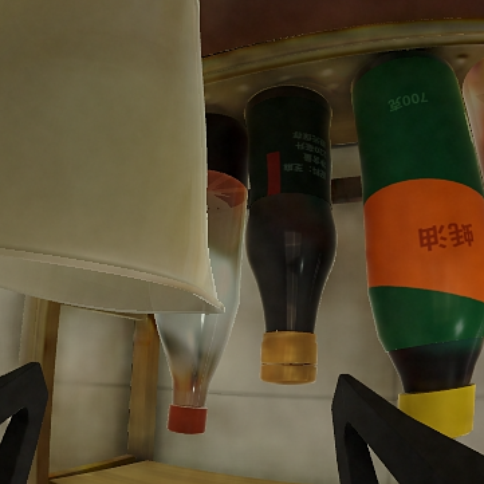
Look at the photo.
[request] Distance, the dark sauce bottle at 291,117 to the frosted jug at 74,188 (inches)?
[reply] 7.9 inches
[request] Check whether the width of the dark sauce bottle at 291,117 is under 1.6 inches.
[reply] Nope
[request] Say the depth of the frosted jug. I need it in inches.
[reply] 4.1 inches
